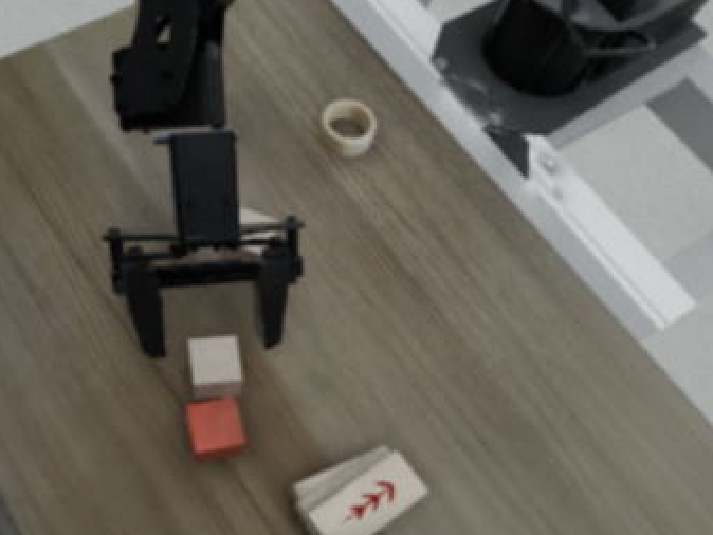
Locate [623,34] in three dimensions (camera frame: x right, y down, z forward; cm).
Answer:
(19.8, -17.1, 54.6)

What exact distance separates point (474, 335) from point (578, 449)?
96 mm

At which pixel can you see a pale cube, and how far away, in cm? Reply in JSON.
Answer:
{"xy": [223, 373], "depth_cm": 32.2}

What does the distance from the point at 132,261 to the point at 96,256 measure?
0.105m

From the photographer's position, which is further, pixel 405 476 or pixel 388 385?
pixel 388 385

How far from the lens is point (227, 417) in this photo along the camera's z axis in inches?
12.19

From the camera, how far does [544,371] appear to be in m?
0.409

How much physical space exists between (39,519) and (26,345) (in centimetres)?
10.8

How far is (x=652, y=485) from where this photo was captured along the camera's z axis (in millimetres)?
385

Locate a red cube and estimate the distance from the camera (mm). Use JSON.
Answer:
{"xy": [221, 443], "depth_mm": 301}

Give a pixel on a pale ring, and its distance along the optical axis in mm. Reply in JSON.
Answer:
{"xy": [354, 111], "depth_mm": 475}

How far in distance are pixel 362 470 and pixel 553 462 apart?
13.4 cm

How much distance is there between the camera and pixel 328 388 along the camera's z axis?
364 mm

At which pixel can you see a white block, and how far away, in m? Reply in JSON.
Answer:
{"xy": [398, 485], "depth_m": 0.300}

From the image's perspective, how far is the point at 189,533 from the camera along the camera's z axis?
29.6 centimetres

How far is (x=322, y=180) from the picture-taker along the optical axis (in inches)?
17.63

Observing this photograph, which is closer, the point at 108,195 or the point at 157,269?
the point at 157,269

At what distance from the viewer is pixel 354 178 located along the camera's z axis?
1.494ft

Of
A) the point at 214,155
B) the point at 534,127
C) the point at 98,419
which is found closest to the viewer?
the point at 214,155

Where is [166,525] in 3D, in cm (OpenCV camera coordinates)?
(-10.5, 14.3, 29.5)

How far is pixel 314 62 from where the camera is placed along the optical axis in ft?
1.661
